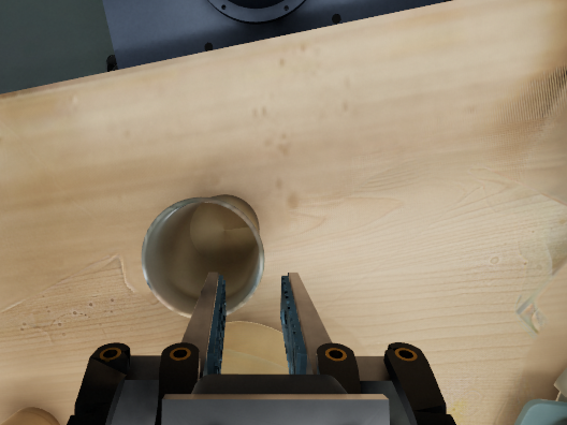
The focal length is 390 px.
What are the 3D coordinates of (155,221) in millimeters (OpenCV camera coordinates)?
(-71, 5, 210)

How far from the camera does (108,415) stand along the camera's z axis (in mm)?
87

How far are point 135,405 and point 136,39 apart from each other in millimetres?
601

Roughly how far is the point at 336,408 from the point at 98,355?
86 mm

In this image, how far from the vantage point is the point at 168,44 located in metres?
0.586

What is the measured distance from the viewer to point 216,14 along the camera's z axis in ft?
1.901

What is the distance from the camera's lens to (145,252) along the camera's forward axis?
0.214 meters

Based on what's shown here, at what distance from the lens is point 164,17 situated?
0.580 m

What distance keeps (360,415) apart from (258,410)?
0.012 m

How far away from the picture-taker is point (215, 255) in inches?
11.50

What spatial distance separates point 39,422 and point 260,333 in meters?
0.214

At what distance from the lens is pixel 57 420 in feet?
1.079

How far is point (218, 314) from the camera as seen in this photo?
144 millimetres

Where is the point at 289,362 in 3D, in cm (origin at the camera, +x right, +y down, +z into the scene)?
(0.2, 5.6, 14.5)

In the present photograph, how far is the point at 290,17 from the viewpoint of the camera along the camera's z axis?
58.0cm

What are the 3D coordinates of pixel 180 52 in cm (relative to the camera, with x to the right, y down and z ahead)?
(-15.7, -23.9, 58.8)
